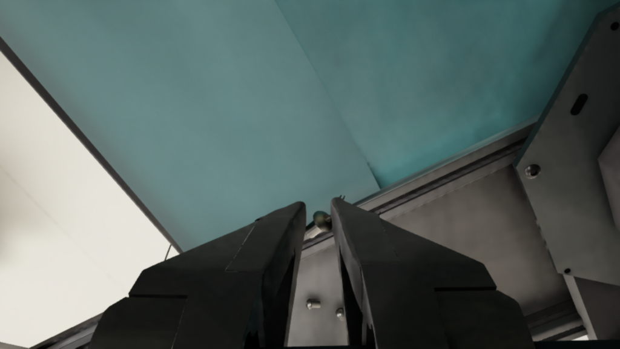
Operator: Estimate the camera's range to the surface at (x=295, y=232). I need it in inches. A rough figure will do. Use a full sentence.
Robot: Along the camera's viewing axis, the surface at (x=295, y=232) is 6 inches out.
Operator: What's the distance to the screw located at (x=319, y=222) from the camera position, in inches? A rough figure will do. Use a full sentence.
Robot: The screw located at (x=319, y=222) is at a depth of 6 inches.
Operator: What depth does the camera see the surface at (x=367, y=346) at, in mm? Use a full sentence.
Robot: In this image, the depth of the surface at (x=367, y=346) is roughly 86 millimeters.
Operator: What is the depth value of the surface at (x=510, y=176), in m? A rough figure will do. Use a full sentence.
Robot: The surface at (x=510, y=176) appears at a camera distance of 0.30 meters.
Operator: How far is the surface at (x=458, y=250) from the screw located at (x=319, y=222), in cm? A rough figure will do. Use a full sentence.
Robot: Taking depth into account, the surface at (x=458, y=250) and the screw located at (x=319, y=222) are 20 centimeters apart.
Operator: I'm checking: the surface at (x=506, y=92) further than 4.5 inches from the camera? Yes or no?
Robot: yes
